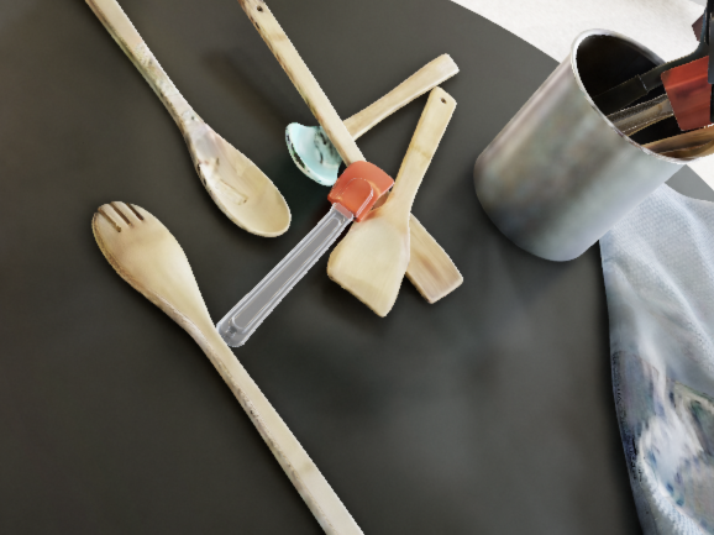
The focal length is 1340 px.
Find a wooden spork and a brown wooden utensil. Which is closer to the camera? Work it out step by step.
Wooden spork: at (156, 260), depth ≈ 91.4 cm
Brown wooden utensil: at (683, 153), depth ≈ 107.9 cm
Compare the depths: 91.4 < 107.9
Answer: wooden spork
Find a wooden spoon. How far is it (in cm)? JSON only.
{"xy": [252, 214], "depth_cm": 99.3}
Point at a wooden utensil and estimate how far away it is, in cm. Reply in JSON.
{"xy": [363, 271], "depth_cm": 100.6}
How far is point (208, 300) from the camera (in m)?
0.928
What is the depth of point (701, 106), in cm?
112.3
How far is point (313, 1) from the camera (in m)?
1.218
